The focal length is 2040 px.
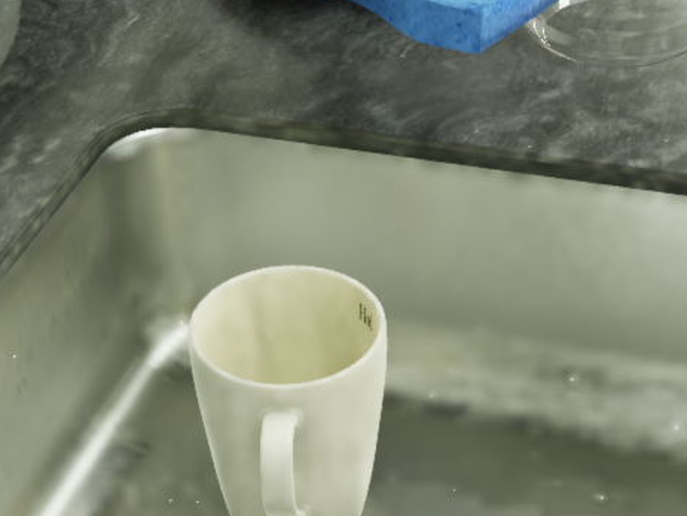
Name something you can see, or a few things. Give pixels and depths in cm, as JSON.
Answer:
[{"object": "cream mug", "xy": [272, 418], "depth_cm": 91.4}]

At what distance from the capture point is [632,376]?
1053 millimetres

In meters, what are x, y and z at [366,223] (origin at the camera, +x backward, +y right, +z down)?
(-1.057, 0.012, -0.018)

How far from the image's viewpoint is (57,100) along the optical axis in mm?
1066

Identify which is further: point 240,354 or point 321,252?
point 321,252

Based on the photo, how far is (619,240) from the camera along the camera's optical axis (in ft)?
3.326

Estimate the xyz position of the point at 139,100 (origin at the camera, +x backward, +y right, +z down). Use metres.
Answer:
(-1.063, -0.107, -0.082)

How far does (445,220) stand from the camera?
1.041 metres

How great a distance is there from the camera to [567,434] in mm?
1052

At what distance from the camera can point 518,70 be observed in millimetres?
1073

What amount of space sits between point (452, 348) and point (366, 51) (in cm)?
16.7

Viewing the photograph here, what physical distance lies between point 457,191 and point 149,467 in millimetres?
211

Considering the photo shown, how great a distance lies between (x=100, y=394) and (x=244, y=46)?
8.06 inches

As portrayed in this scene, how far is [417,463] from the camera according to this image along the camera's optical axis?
1.041m

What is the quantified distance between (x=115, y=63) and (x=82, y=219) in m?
0.112

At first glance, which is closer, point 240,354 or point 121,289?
point 240,354

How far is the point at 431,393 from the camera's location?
1.079 m
